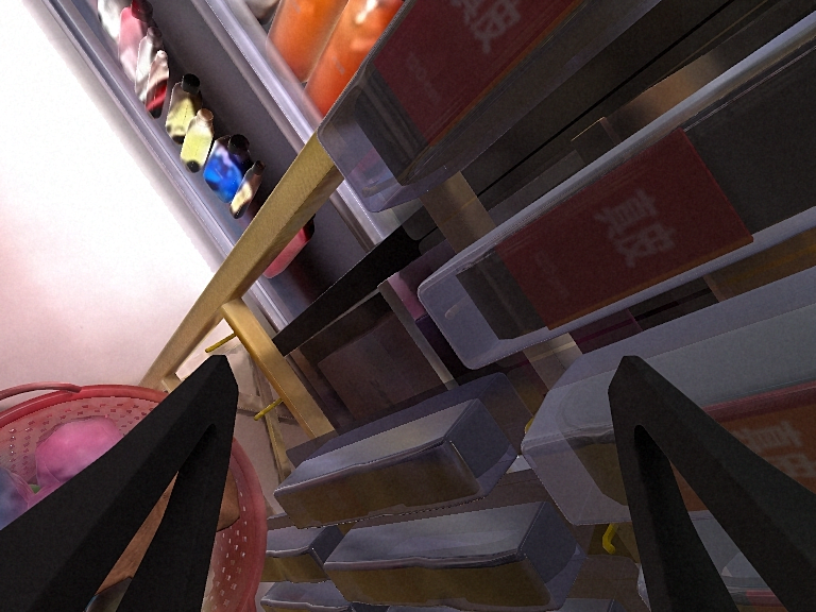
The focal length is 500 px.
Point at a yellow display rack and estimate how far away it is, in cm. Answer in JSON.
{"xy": [281, 214], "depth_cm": 37.4}
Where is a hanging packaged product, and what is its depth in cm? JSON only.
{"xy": [624, 208], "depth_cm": 15.5}
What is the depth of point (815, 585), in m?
0.062
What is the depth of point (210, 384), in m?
0.104
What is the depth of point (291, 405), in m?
0.516
